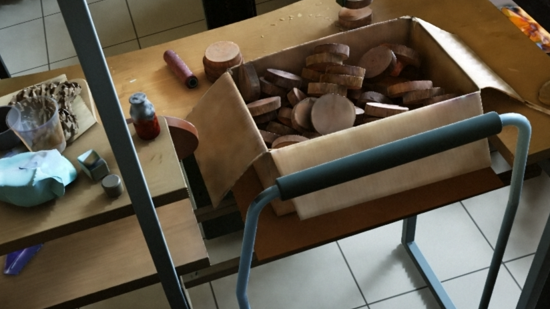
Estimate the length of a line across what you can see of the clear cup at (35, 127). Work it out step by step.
Actual size ≈ 6.8 cm
Opposite edges: (14, 132), (60, 122)
Size in the image = √((60 - 14)² + (132 - 122)²) = 47 px
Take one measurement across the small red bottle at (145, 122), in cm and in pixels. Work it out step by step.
Actual size ≈ 7.4 cm
Opposite edges: (135, 92), (151, 140)
Size in the image = √((151 - 135)² + (140 - 92)²) = 51 px
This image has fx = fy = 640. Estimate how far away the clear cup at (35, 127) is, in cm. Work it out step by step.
Distance from the camera = focal length · actual size / size in the image = 640 · 6.8 / 47 = 92.6 cm
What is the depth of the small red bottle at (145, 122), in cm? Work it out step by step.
Distance from the camera = focal length · actual size / size in the image = 640 · 7.4 / 51 = 92.9 cm
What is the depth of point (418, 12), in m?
1.352
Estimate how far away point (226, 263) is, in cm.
112.5
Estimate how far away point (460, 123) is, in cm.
89.8
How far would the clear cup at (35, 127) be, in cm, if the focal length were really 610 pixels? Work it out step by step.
Distance from the camera = focal length · actual size / size in the image = 610 · 6.8 / 47 = 88.3 cm
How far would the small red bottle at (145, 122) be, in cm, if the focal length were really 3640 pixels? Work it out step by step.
Distance from the camera = focal length · actual size / size in the image = 3640 · 7.4 / 51 = 528.2 cm
